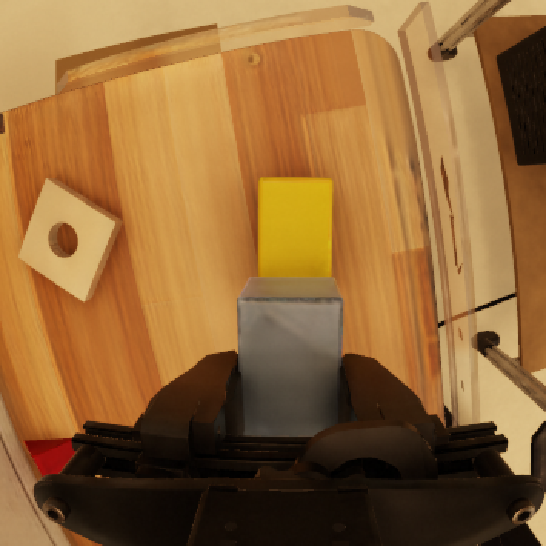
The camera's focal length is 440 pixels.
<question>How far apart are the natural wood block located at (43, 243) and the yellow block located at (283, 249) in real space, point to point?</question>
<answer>11.7 cm</answer>
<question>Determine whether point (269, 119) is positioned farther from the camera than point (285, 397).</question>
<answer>yep</answer>
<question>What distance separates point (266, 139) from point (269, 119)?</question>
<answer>0.9 cm</answer>
